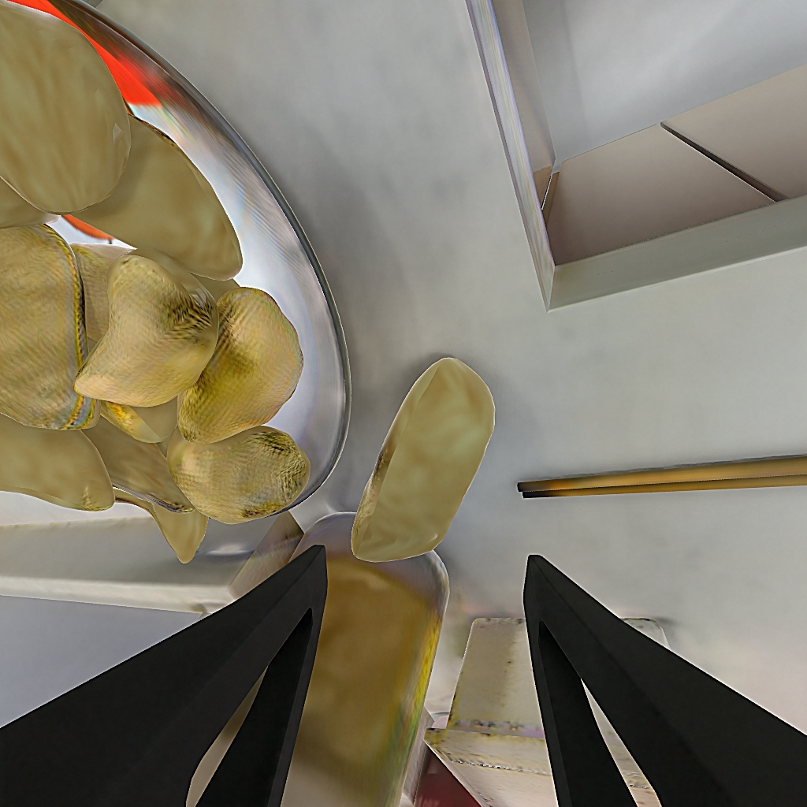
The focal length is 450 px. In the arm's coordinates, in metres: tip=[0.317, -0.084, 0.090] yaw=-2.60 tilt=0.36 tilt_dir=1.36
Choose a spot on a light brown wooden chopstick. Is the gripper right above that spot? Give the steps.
Light brown wooden chopstick: pixel (800, 464)
Spot straight below the gripper: (455, 471)
Offset right in the picture ≈ 0.104 m
Offset up in the picture ≈ -0.003 m
Picture right, in the arm's axes = (cos(yaw), sin(yaw)) = (cos(-2.60), sin(-2.60)) = (-0.857, -0.516)
Picture up, in the arm's axes = (-sin(yaw), cos(yaw)) = (0.516, -0.857)
Move = offset right × picture right + offset up × picture up = 0.104 × (-0.857, -0.516) + (-0.003) × (0.516, -0.857) = (-0.091, -0.051) m
New position = tip + move = (0.317, -0.084) + (-0.091, -0.051) = (0.226, -0.135) m
Distance to move = √((-0.091)² + (-0.051)²) = 0.104 m
Lined up (within 0.02 m)? 0.104 ≥ 0.02, so no
